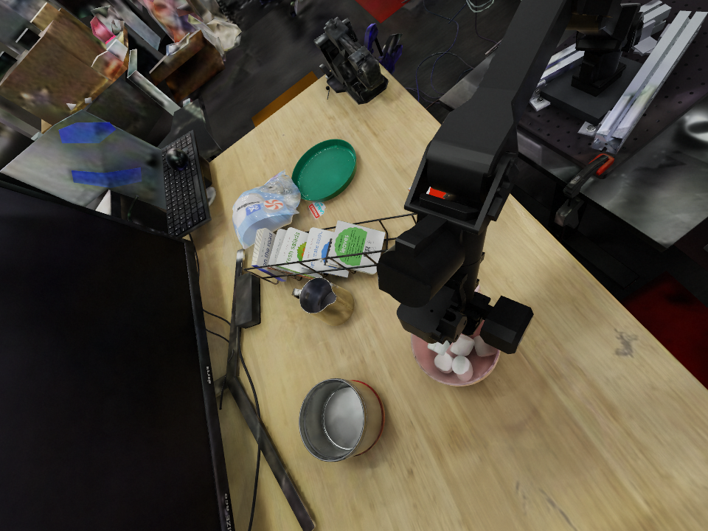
The camera is separated from pixel 363,360 by 582 mm.
The direct distance between the black keyboard @ 189,182 and pixel 186,490 works out to 763 mm.
Of the black keyboard @ 189,182 and the round metal container @ 336,425, the one sitting further away is the black keyboard.
Going straight from the round metal container @ 336,425 to the black rectangular block @ 244,302 covers 342 mm.
Pixel 363,360 and the marshmallow bag @ 279,212 sit about 374 mm from each other.
